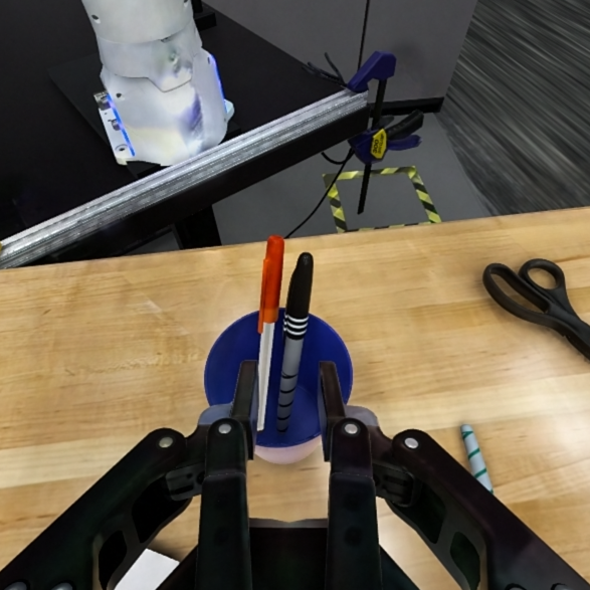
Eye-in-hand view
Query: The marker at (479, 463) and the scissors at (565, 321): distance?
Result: 14.3cm
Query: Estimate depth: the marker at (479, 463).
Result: 25.9cm
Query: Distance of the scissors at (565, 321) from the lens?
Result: 31.3cm
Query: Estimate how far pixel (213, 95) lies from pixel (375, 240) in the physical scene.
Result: 29.6cm
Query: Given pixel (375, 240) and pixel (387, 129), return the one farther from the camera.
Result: pixel (387, 129)
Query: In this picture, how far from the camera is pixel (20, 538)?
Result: 24.1cm
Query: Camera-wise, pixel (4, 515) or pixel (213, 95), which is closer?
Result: pixel (4, 515)
